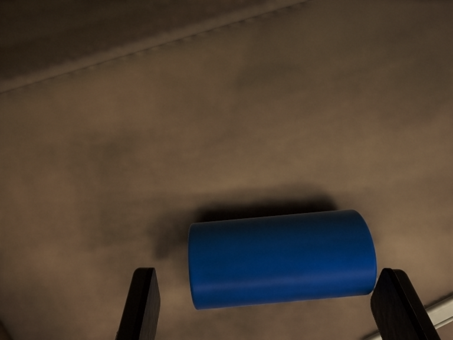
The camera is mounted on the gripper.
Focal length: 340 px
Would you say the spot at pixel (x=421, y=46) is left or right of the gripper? right
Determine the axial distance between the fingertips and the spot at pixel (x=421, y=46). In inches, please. 1.4
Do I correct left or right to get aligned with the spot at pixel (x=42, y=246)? left
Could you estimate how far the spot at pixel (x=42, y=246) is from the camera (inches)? 5.2
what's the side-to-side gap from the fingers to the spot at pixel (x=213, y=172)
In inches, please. left 0.8
